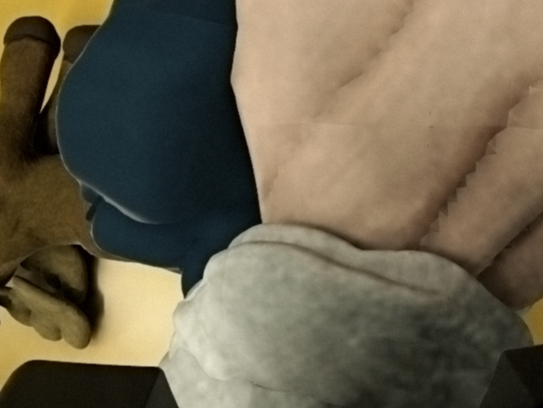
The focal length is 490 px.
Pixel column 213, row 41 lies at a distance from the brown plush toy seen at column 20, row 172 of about 13.9 centimeters.
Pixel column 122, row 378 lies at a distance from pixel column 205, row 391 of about 9.9 centimeters.
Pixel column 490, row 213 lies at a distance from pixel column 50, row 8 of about 31.2 centimeters.
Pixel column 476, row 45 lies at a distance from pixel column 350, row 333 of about 7.9 centimeters.
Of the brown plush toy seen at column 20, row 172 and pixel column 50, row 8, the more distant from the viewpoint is pixel column 50, row 8.
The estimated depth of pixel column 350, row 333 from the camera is 11.6 centimeters.
